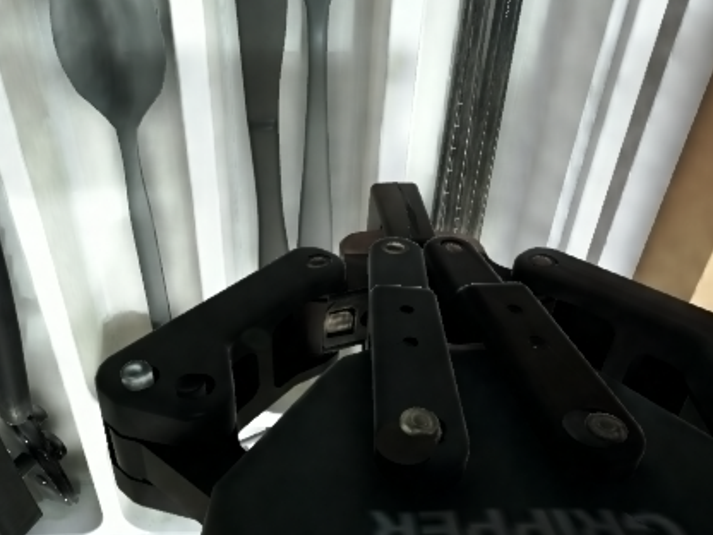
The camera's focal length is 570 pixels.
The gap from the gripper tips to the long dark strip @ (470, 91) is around 0.07 m.
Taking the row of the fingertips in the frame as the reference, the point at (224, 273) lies below it.
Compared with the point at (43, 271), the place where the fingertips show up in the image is higher.
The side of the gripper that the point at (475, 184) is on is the right.
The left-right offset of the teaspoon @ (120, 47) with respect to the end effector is 0.09 m to the left.
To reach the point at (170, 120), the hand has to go left.
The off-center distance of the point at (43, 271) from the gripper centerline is 0.12 m to the left.
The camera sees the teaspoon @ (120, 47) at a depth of 0.20 m.
